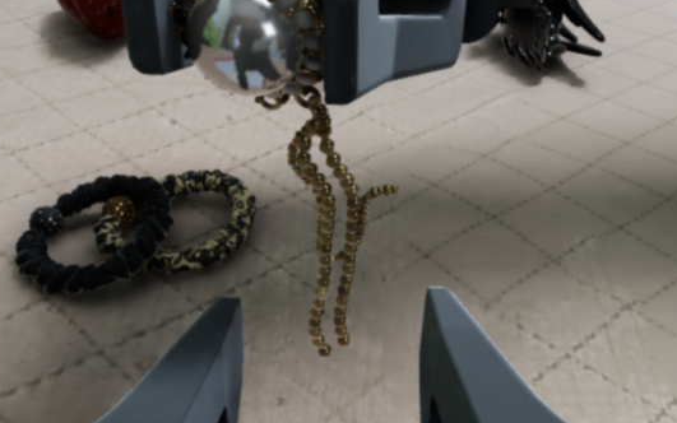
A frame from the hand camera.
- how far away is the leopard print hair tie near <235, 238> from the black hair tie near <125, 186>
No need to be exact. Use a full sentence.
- The estimated distance from the leopard print hair tie near <235, 238> to the black hair tie near <125, 186> is 5 cm.
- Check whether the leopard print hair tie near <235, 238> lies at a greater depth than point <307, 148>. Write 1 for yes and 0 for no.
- 1
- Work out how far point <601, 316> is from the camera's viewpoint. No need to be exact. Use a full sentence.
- Point <601, 316> appears at a camera distance of 29 cm.
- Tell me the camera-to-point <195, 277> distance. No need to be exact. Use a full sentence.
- The camera is separated from point <195, 277> by 31 cm.
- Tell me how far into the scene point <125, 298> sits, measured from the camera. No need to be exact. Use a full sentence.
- Measured from the camera, point <125, 298> is 30 cm away.
